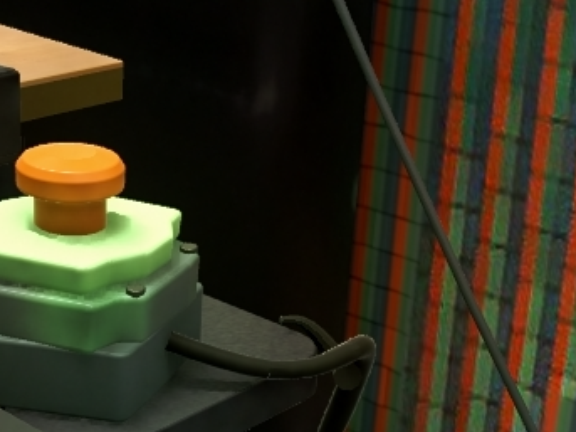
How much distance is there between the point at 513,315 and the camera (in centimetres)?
114.8

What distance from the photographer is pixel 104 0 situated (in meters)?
1.186

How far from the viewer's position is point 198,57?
1.159 m

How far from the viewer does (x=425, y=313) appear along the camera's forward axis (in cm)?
120.1

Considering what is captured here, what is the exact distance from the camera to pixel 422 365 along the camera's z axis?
1214mm

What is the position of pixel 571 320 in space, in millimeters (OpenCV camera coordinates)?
(222, 81, 1113)

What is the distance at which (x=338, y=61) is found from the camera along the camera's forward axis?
1.103m

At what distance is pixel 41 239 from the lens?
55.2 centimetres

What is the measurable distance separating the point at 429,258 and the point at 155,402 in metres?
0.647

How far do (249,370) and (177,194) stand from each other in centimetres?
64.1

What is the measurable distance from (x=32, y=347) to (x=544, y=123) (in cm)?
63.6

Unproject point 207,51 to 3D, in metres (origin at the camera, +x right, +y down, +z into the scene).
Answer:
(-0.064, -0.132, 1.154)

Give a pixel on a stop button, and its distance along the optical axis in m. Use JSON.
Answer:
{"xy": [79, 293], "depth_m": 0.535}

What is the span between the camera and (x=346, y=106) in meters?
1.111
